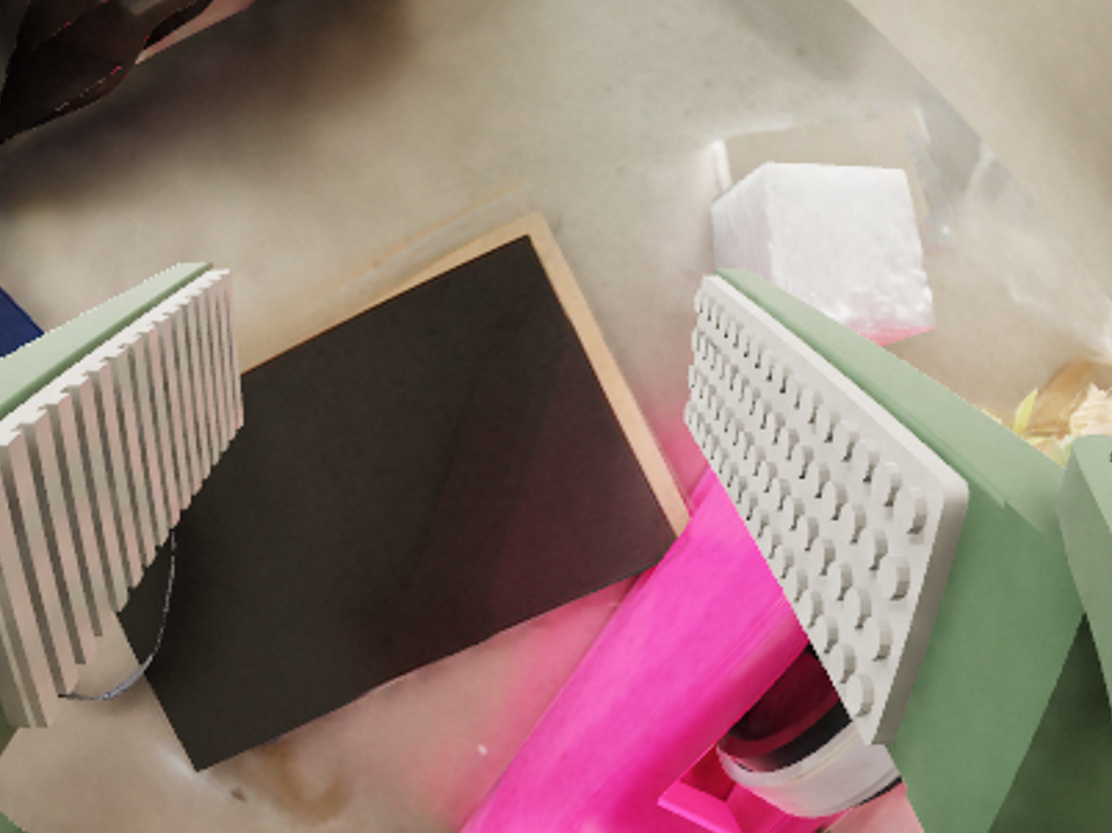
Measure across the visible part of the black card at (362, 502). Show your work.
Physical span ≈ 18.4 cm
Endpoints: (119, 623), (622, 375)
Span in the image = √((622 − 119)² + (623 − 375)²) = 561 px
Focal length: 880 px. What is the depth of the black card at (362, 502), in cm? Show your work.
Distance = focal length × physical span ÷ span in the image = 880 × 18.4 ÷ 561 = 28.9 cm
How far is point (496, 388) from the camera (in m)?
0.27
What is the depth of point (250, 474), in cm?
27.5
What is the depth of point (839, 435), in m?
0.06
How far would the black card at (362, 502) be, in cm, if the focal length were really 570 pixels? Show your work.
Distance = focal length × physical span ÷ span in the image = 570 × 18.4 ÷ 561 = 18.7 cm
